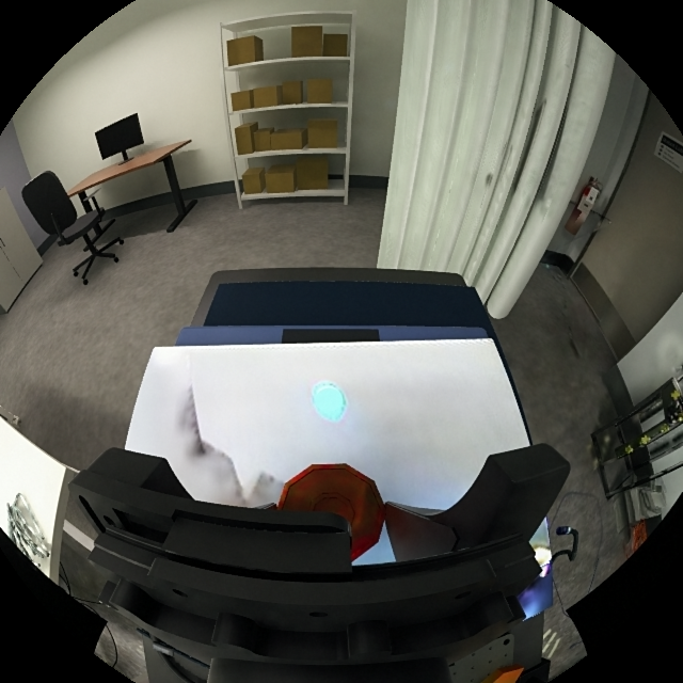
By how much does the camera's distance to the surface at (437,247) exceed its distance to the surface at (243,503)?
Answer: 1.19 meters
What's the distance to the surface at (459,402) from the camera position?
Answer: 0.24 meters
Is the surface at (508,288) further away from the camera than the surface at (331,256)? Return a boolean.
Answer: False
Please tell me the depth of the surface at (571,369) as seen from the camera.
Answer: 1.30 meters
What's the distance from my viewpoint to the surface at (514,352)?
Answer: 1.37 meters
